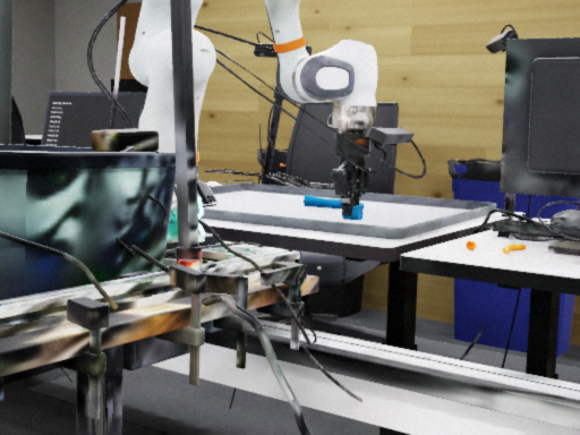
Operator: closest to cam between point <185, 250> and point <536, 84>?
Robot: Point <185, 250>.
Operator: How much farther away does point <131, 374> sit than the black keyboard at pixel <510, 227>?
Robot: 1.2 m.
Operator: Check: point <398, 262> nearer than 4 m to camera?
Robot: Yes.
